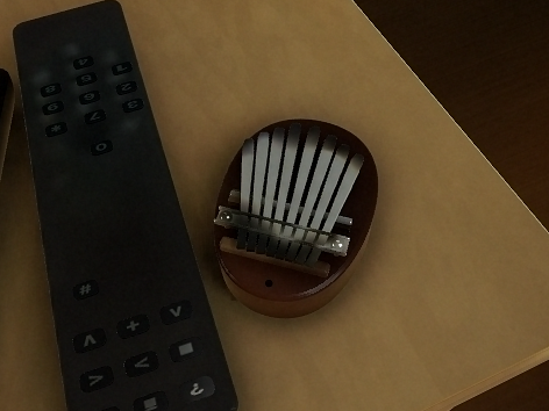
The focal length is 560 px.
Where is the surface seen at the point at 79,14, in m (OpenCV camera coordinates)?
(-0.077, -0.075, 0.217)

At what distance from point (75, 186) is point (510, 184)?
1.02 metres

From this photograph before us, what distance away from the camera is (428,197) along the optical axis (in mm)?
201

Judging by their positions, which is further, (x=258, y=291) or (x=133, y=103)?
(x=133, y=103)

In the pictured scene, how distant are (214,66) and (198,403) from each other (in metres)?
0.14

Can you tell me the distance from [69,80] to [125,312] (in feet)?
0.30

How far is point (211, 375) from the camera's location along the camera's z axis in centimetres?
15.0

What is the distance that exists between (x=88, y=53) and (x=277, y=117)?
2.97 inches

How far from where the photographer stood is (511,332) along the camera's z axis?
176 mm

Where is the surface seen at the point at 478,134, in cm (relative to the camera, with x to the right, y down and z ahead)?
(40.0, -14.1, 113.0)

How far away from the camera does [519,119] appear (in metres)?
1.15

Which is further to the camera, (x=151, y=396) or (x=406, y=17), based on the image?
(x=406, y=17)

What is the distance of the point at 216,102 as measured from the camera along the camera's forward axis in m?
0.23

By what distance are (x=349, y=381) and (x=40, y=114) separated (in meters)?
0.14

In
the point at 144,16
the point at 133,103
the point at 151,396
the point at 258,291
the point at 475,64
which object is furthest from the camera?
the point at 475,64

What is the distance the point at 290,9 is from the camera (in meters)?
0.25

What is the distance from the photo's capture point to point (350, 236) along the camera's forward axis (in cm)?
17.6

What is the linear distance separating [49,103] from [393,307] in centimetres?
13.6

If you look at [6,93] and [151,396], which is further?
[6,93]

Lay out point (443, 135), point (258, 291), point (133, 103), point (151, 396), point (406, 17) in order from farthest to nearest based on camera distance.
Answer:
point (406, 17)
point (443, 135)
point (133, 103)
point (258, 291)
point (151, 396)

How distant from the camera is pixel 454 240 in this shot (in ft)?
0.63

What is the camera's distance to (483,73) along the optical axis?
1.21 meters

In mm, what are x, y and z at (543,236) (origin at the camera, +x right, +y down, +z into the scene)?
(89, 10, 192)
